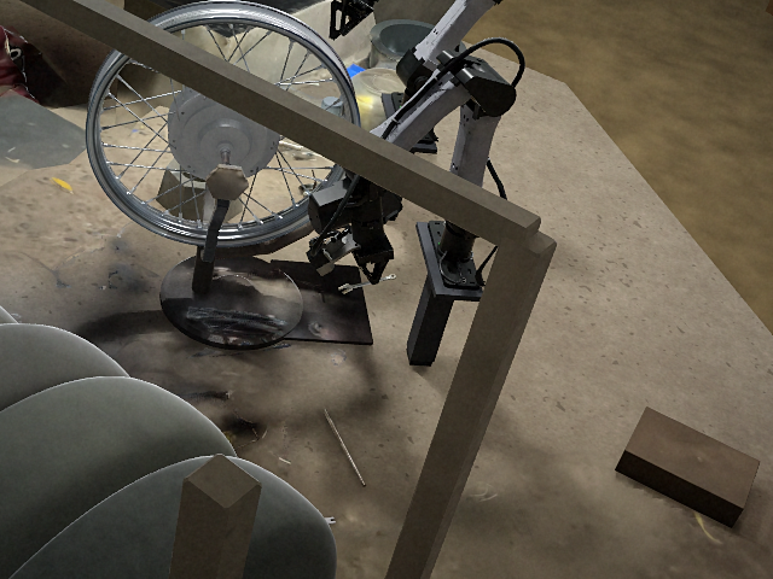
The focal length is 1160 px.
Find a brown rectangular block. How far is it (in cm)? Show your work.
Pixel: (684, 473)
Endpoints: (630, 437), (748, 496)
Size in pixels = √((748 - 630)² + (496 - 437)²) = 132 px
Actual size ≈ 23.5 cm
Distance = focal length × actual size / size in pixels = 1160 × 23.5 / 132 = 206.5 cm
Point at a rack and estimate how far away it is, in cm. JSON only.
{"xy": [420, 182], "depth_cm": 84.3}
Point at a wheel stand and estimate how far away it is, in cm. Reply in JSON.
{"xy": [226, 305], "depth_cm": 237.0}
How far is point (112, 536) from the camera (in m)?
0.929
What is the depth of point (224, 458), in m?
0.617
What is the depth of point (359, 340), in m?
2.390
